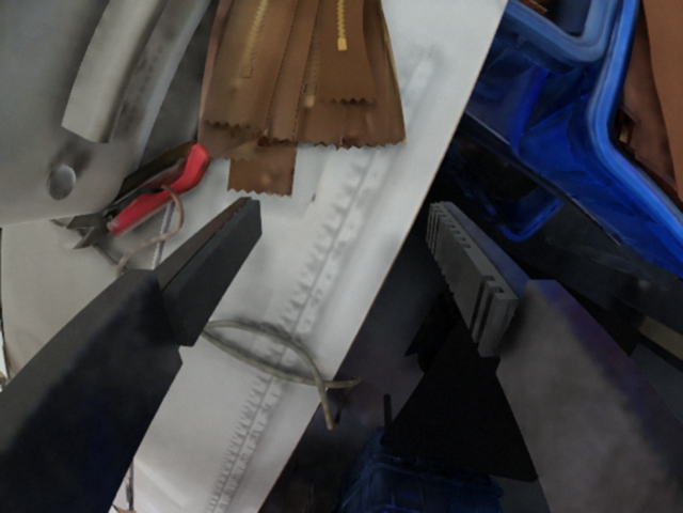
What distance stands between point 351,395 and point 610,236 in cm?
88.3

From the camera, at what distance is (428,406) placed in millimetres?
639

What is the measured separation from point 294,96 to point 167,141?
0.233 ft

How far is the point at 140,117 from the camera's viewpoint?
0.433ft

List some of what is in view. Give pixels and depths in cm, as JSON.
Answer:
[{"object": "brown zipper", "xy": [257, 59], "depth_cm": 12.5}, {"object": "grey cord", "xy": [347, 390], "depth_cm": 19.8}]

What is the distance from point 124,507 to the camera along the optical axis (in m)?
0.225

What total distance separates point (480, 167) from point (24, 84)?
0.638 meters

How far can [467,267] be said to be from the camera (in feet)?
0.205

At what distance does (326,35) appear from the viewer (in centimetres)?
12.2

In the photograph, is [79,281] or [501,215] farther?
[501,215]

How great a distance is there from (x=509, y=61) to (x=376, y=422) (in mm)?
1087

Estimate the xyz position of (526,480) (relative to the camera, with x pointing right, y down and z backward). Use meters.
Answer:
(0.508, 0.614, -0.670)

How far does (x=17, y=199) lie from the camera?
8.2 centimetres

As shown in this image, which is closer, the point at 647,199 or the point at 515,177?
the point at 647,199

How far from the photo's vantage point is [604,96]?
169 millimetres

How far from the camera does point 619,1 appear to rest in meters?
0.154

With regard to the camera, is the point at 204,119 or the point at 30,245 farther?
the point at 30,245

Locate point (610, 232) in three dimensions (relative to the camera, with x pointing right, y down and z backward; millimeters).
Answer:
(401, -36, -382)
